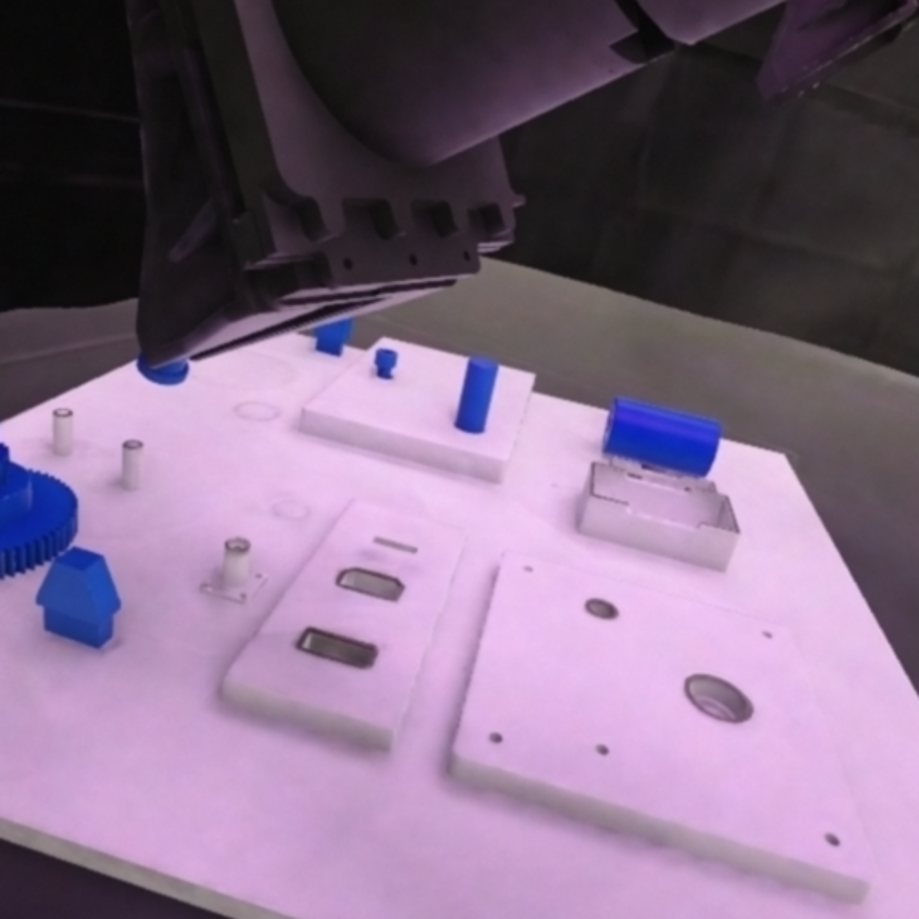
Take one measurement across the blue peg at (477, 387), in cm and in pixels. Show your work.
Physical size: about 3.8 cm
Opposite edges: (468, 432), (484, 358)
Size in the image = sqrt((484 - 468)^2 + (432 - 358)^2) = 76 px
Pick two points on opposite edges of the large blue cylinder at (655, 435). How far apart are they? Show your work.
Physical size: about 6.0 cm
Opposite edges: (607, 424), (717, 451)
Size in the image = sqrt((717 - 607)^2 + (451 - 424)^2) = 113 px
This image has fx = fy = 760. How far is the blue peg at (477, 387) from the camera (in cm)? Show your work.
Distance = focal length * physical size / size in the image = 760 * 3.8 / 76 = 38.0 cm
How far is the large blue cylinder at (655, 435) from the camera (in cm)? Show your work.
Distance = focal length * physical size / size in the image = 760 * 6.0 / 113 = 40.4 cm
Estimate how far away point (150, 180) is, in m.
0.182
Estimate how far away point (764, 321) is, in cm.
135.7
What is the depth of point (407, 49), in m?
0.125
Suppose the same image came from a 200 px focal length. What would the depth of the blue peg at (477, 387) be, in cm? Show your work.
Distance = focal length * physical size / size in the image = 200 * 3.8 / 76 = 10.0 cm
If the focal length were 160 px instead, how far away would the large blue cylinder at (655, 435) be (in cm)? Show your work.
Distance = focal length * physical size / size in the image = 160 * 6.0 / 113 = 8.5 cm
